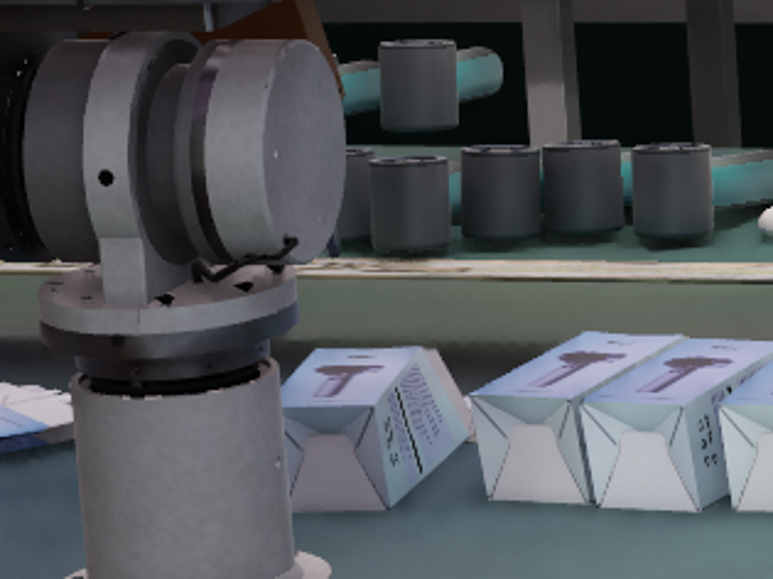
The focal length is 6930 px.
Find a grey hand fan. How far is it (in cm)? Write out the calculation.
Pixel: (423, 217)
Endpoints: (414, 157), (414, 249)
Size in the image = 249 - 157 = 92 px
Real size ≈ 5.8 cm
Distance = focal length · real size / size in the image = 6930 · 5.8 / 92 = 436.9 cm
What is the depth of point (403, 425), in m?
3.707
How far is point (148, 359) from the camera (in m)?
3.292
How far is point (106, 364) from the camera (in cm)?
330.2
